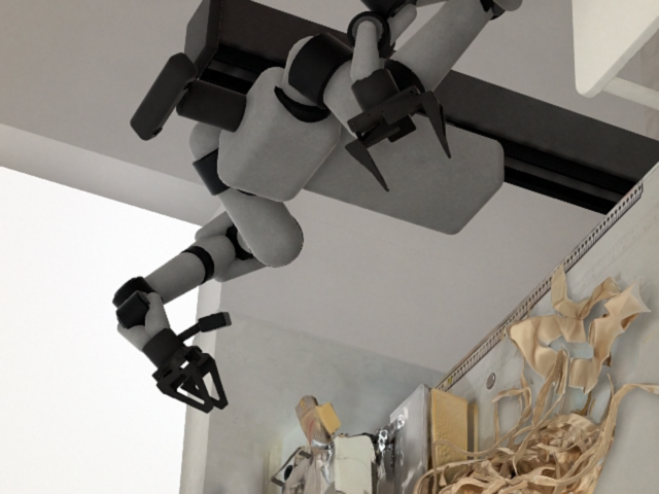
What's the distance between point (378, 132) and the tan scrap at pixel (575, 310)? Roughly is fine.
About 36 cm, straight-line.
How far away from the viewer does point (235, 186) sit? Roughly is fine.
It's 300 cm away.
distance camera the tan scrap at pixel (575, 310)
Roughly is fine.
Depth: 266 cm.
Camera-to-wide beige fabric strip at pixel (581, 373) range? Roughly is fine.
260 cm.
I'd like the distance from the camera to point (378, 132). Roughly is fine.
I'd say 264 cm.
